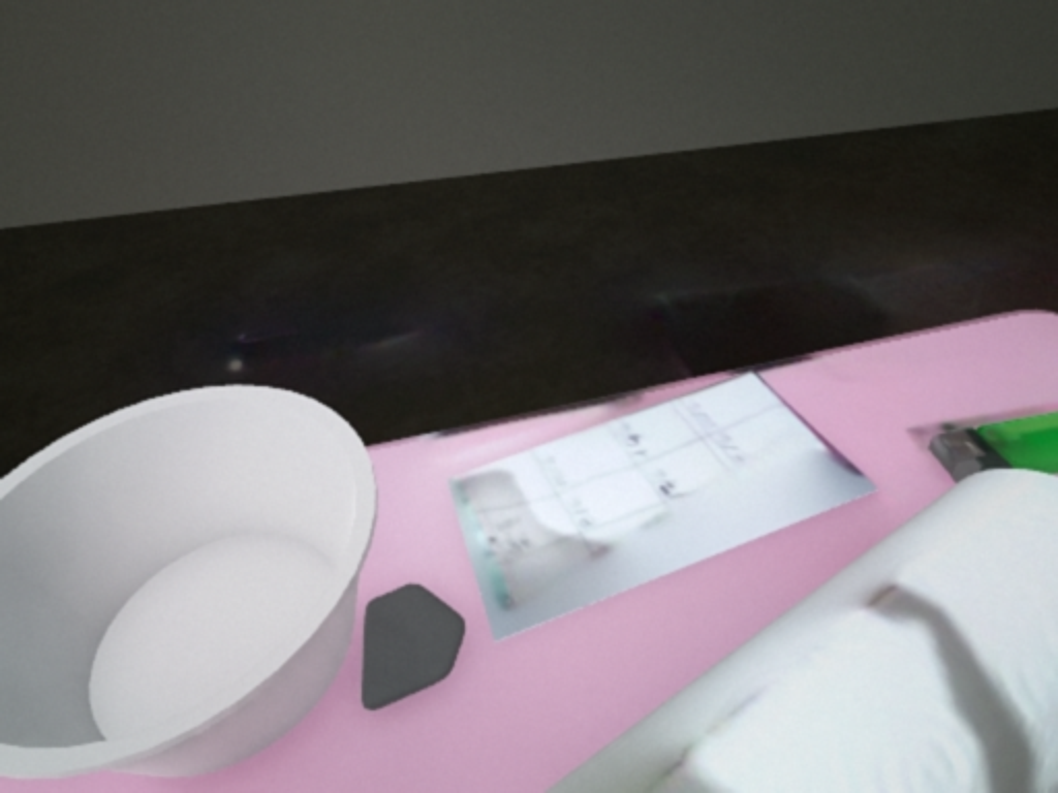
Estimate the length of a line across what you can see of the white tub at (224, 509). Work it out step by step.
True size ~ 12.4 cm
Opposite edges: (189, 390), (189, 775)
Size in the image = 775 - 390 = 385 px
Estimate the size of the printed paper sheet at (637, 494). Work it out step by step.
True size ~ 14.8 cm
Opposite edges: (471, 560), (811, 425)
Size in the image = sqrt((811 - 471)**2 + (560 - 425)**2) = 366 px
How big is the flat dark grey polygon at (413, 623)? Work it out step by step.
True size ~ 3.7 cm
Opposite edges: (413, 584), (413, 693)
Size in the image = 693 - 584 = 109 px
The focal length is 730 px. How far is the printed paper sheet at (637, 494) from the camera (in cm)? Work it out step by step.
Distance = focal length * true size / size in the image = 730 * 14.8 / 366 = 29.5 cm
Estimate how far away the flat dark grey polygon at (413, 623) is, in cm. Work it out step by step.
Distance = focal length * true size / size in the image = 730 * 3.7 / 109 = 24.8 cm
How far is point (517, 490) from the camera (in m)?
0.29
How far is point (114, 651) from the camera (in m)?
0.25
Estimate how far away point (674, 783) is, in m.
0.14
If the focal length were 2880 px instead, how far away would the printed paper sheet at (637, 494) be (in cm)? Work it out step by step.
Distance = focal length * true size / size in the image = 2880 * 14.8 / 366 = 116.5 cm
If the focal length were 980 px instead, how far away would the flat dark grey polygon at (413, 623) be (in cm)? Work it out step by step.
Distance = focal length * true size / size in the image = 980 * 3.7 / 109 = 33.3 cm
